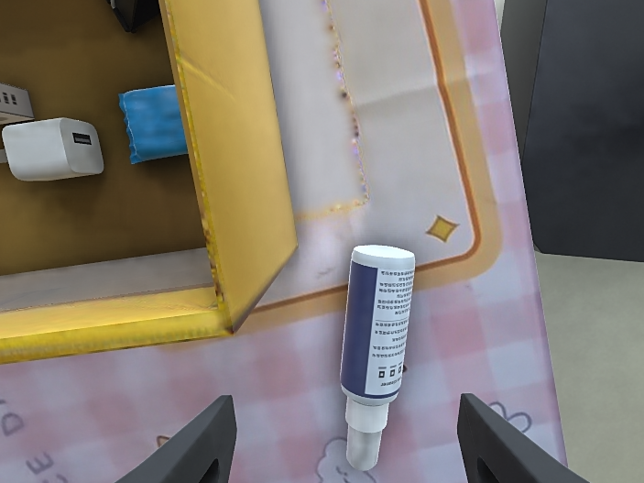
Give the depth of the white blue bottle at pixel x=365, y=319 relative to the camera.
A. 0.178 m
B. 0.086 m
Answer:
A
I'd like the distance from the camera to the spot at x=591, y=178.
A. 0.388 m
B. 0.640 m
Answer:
B
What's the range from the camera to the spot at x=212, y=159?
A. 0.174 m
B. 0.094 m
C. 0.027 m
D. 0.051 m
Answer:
B
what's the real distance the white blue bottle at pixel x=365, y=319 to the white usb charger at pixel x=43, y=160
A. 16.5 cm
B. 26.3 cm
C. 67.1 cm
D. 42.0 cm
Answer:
A
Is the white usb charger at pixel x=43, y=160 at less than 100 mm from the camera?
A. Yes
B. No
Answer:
B
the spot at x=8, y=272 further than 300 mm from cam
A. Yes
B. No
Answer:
B
